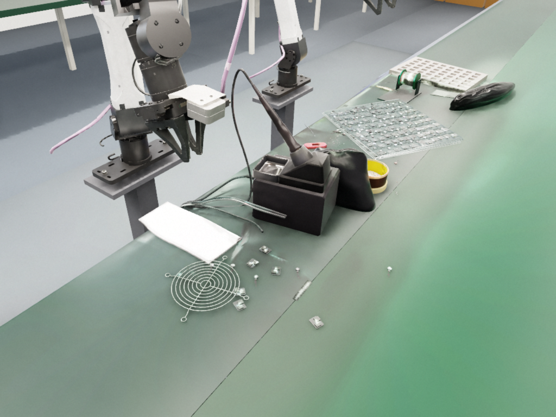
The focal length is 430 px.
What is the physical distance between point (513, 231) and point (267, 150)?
1868 millimetres

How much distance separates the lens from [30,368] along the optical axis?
1.948 ft

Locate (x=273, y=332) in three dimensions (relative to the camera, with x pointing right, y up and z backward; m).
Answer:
(-0.006, -0.190, -0.659)

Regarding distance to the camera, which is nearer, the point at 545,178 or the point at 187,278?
the point at 187,278

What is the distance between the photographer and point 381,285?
74.7 centimetres

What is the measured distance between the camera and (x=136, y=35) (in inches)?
22.27

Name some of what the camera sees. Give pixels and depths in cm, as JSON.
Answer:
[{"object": "white paper sheet", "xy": [216, 241], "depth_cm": 81.6}, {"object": "black soldering iron stand", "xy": [308, 177], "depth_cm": 79.2}, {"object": "black plastic bag", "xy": [464, 103], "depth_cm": 134.4}]

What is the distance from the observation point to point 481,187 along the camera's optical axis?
1.01 metres

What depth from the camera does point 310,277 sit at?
755 mm

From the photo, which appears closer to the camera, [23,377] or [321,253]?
[23,377]

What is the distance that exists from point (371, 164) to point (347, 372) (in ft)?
1.77

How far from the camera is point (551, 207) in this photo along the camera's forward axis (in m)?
0.96

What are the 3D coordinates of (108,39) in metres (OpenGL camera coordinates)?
(-0.319, 0.317, -0.806)

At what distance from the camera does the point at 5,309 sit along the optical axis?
1.59m

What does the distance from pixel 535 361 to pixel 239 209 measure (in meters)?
0.58

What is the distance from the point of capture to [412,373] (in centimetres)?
61.1

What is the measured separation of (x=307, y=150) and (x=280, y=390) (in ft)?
1.36

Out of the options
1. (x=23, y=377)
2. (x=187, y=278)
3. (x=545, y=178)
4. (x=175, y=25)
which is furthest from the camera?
(x=545, y=178)
